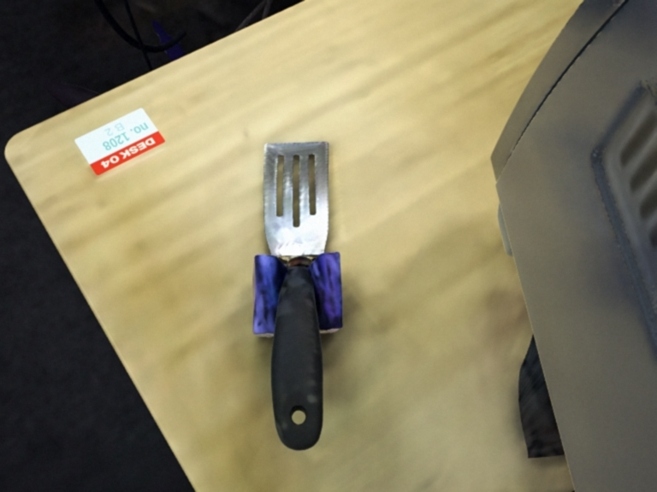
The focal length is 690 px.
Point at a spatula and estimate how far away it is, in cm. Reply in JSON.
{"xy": [281, 298], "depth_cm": 37.1}
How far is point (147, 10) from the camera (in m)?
1.640
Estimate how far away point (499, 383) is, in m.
0.403
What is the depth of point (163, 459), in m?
1.175
